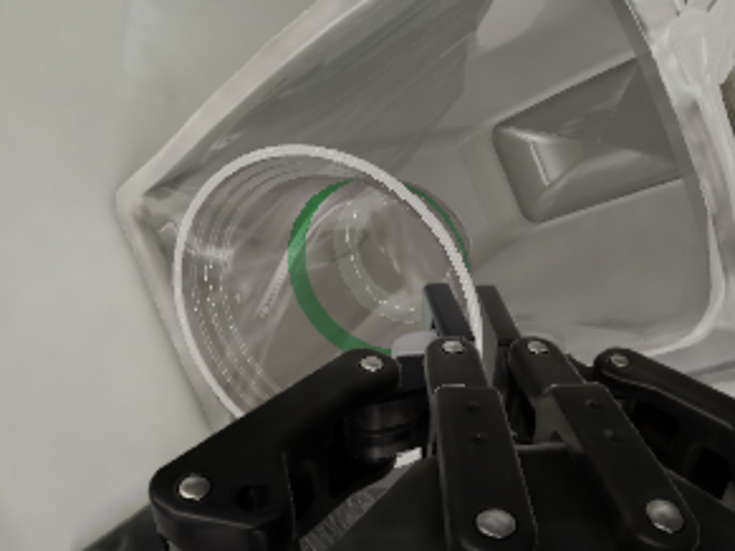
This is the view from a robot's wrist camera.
Question: I want the depth gap: how far behind the point at [400, 418] is the point at [41, 441], in mm? Digits only.
Answer: 301

Question: Roughly how far is the point at [71, 276] from the point at [711, 509] in the actual scene, in mm? Digits only.
Answer: 520

Question: how far away is the point at [71, 276] from the camera in this shot
Answer in mm. Digits only.
Answer: 486

Question: Looking at this photo, what's the depth of the point at [412, 372], in mm? Digits only.
Answer: 126

Question: what's the real distance the point at [400, 418] to the point at [41, 441]
Answer in mm. Digits only.
Answer: 421

Question: For this image, determine the depth of the point at [170, 377]. Answer in mm. Digits only.
Answer: 535

